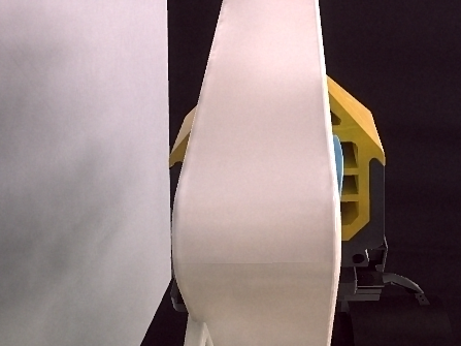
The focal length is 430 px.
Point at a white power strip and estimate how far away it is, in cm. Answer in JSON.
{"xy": [239, 283], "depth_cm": 7.0}
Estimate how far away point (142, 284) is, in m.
0.481
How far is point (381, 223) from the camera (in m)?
0.170
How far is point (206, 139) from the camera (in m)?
0.079
